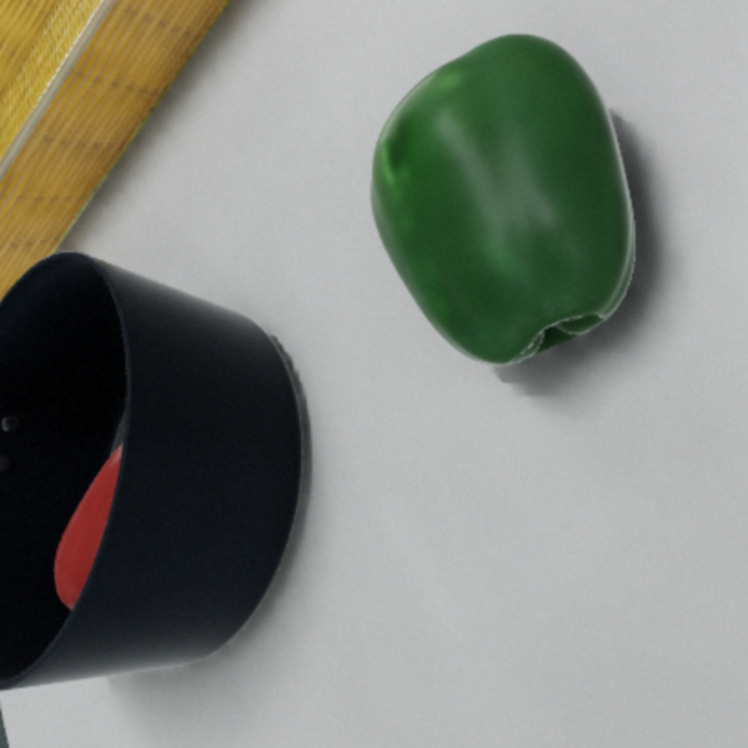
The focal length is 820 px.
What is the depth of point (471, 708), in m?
0.257
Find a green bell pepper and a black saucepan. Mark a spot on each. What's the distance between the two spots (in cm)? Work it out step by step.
Green bell pepper: pixel (482, 246), depth ≈ 22.9 cm
Black saucepan: pixel (191, 400), depth ≈ 29.3 cm
Difference across the image ≈ 10.8 cm
Depth difference = 29.3 - 22.9 = 6.4 cm
Distance = √(difference across the image² + depth difference²) = √(10.8² + 6.4²) = 12.6 cm
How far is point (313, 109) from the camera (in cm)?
39.0
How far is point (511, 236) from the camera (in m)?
0.226
